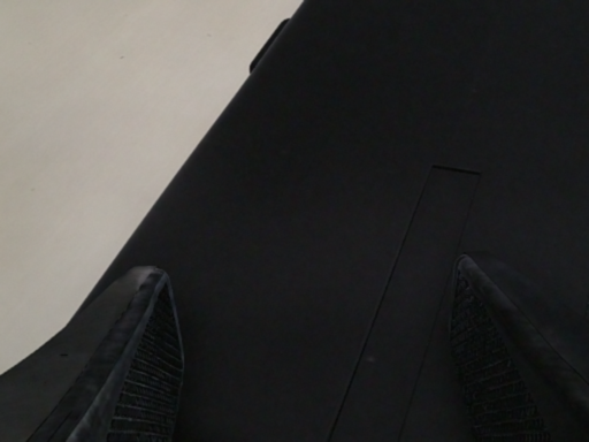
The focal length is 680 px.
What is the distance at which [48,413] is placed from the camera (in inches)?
2.81

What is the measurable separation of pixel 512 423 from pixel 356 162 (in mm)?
82

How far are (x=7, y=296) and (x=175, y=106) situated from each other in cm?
10.4

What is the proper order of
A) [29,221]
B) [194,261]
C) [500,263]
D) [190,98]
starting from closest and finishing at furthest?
[500,263] < [194,261] < [29,221] < [190,98]

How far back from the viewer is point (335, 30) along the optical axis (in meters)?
0.203

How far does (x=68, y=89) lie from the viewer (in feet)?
0.946

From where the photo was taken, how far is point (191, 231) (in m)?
0.151

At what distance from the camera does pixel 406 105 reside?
0.571 ft

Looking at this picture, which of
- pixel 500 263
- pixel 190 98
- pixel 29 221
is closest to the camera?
pixel 500 263

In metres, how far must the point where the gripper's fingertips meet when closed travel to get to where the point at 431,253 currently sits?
0.031

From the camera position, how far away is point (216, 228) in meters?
0.151

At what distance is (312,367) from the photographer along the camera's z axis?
123 millimetres

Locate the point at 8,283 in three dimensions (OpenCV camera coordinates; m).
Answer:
(-0.093, 0.020, 0.219)

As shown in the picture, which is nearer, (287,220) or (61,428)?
(61,428)

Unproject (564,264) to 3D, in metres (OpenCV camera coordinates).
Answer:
(0.053, 0.008, 0.132)

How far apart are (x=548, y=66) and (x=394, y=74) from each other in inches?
1.58

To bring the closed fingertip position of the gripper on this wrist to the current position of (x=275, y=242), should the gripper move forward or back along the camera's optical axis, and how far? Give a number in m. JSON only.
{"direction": "forward", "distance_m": 0.022}

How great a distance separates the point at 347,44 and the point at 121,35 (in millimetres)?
156

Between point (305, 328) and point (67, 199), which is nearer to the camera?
point (305, 328)

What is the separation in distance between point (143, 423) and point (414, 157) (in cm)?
9.1

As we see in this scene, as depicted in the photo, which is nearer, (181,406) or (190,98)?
(181,406)

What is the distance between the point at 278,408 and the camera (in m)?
0.118

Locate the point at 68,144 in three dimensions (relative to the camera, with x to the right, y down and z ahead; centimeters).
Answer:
(-8.8, -3.0, 26.4)

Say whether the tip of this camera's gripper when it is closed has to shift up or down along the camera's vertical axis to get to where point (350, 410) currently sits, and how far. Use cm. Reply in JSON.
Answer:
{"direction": "down", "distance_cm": 1.8}

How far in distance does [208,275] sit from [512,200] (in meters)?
0.067

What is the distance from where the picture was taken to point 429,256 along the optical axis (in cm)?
13.9

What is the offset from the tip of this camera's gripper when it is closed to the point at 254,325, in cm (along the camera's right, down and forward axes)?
(-1.1, 0.5, 0.8)
